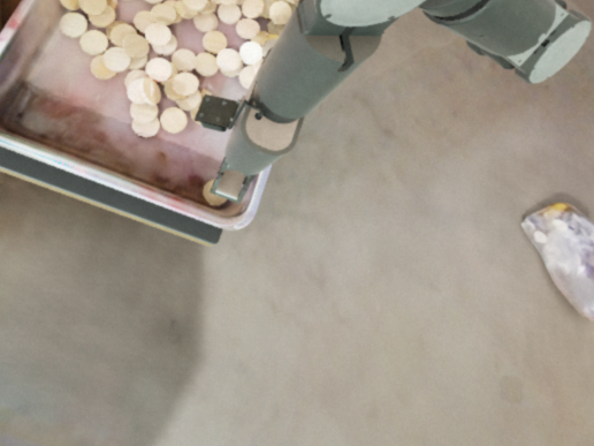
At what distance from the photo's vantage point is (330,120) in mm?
1361

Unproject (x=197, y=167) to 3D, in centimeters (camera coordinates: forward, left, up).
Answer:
(55.2, 13.1, 7.7)

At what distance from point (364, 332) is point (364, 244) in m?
0.239

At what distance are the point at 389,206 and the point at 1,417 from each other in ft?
3.598

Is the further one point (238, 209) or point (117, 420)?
point (117, 420)

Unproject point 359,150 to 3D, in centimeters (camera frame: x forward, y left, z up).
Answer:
(139.1, -20.2, 24.9)

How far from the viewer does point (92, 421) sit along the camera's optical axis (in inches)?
37.57

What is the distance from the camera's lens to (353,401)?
1.233 metres

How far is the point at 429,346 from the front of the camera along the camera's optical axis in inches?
54.08

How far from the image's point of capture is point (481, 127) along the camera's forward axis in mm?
1676

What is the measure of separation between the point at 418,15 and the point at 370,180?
2.601 feet

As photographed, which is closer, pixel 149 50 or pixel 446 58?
pixel 149 50

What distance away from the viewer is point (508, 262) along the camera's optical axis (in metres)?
1.589

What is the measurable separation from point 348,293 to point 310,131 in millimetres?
484

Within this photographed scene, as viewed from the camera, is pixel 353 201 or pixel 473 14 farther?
pixel 353 201

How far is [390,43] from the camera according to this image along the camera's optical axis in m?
1.551

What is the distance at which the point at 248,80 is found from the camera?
1.882 feet

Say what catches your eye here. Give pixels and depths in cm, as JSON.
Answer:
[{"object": "shallow rectangular tray", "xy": [53, 75], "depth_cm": 50.1}]
